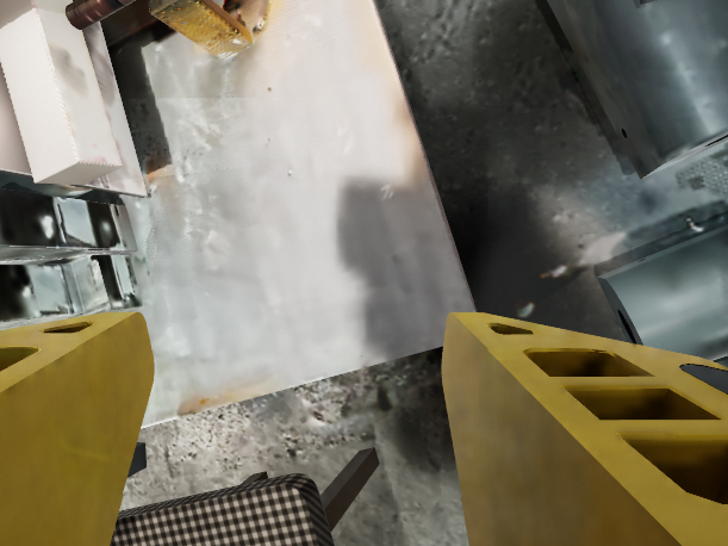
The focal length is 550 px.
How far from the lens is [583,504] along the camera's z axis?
4.6cm

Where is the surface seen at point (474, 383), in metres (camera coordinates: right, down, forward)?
(0.015, 0.015, 0.077)

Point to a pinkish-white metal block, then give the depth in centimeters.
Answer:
[60, 72], 30.9 centimeters

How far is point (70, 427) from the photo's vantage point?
2.67 inches

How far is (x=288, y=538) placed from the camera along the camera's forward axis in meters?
0.51

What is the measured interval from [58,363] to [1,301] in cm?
32.0

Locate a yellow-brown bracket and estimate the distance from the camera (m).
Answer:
(165, 4), 0.316 m

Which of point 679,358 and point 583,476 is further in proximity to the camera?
point 679,358

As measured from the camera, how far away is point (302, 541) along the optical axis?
1.648 ft

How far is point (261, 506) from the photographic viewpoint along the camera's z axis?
51.3 centimetres

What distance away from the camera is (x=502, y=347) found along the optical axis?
0.07m

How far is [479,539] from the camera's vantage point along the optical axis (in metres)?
0.08

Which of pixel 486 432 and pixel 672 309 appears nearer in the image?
pixel 486 432

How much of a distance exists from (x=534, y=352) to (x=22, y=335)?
2.69 inches

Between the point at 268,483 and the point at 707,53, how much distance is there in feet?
1.83

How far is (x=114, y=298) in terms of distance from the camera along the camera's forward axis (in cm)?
38.8

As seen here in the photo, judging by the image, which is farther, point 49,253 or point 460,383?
point 49,253

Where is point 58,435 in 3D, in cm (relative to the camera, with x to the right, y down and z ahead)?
(-3.7, 2.0, 6.5)

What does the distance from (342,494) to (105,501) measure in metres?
0.63
